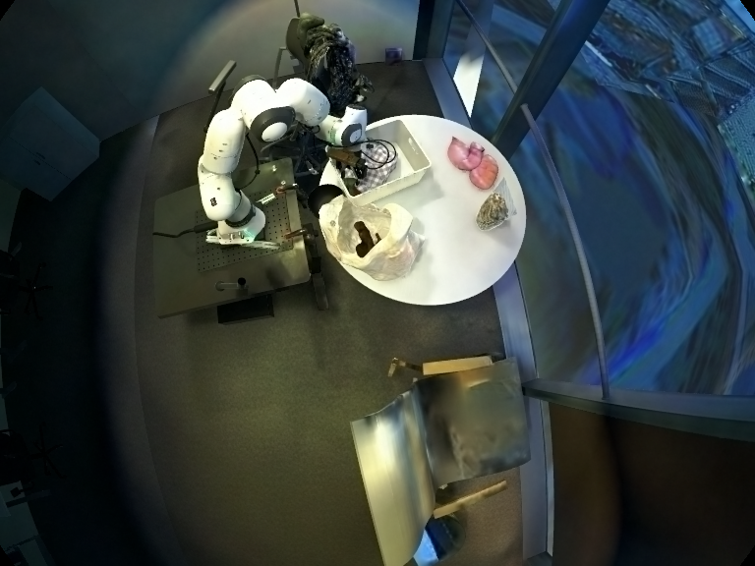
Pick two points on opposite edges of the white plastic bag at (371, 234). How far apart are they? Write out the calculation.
Real size ≈ 40.1 cm
Edge pixels: (320, 209), (415, 256)
Size in the image = √((415 - 320)² + (256 - 209)²) = 106 px
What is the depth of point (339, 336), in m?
2.005
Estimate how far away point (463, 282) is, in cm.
132.1
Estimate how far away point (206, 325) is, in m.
2.003
